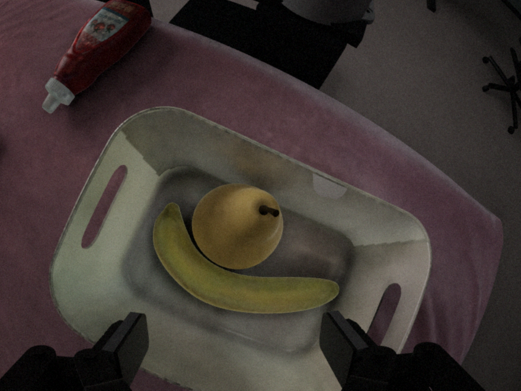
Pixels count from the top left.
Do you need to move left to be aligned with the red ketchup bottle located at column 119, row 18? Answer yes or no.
Yes.
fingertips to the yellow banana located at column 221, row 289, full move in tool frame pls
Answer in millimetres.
9 mm left, 18 mm down and 90 mm forward.
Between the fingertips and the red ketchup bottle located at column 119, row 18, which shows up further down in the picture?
The fingertips.
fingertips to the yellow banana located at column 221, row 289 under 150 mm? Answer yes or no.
Yes.
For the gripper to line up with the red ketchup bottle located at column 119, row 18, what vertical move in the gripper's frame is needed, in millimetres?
266 mm up.
